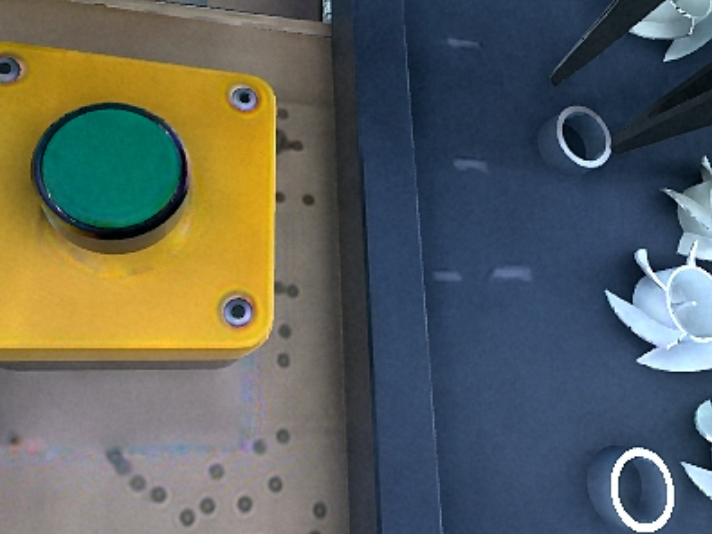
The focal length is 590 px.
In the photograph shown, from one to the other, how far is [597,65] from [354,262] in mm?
137

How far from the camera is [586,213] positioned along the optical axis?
215 millimetres

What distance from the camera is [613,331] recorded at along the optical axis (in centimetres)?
20.9

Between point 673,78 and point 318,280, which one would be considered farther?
point 673,78

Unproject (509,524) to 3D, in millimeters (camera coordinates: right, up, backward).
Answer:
(46, -76, -183)

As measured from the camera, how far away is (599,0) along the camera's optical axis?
0.240 m

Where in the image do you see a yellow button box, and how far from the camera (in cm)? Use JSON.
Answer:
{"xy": [63, 271], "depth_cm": 11.9}

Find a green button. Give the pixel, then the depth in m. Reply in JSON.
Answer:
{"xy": [94, 174], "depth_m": 0.113}

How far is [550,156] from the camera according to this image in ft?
0.689

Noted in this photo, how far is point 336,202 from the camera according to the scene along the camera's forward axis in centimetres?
20.1

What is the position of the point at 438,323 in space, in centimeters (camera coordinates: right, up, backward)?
(2.6, -1.7, -18.8)

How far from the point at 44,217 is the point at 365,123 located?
95 millimetres

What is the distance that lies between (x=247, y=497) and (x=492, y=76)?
163mm

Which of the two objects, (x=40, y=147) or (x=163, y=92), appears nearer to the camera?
(x=40, y=147)

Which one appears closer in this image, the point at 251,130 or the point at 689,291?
the point at 251,130

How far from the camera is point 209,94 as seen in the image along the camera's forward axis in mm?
137

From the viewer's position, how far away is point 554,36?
0.228 meters

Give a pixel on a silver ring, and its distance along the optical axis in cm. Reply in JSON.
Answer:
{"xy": [644, 460], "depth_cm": 19.5}

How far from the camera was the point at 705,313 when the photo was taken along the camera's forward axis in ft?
0.687

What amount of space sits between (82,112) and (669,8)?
225mm
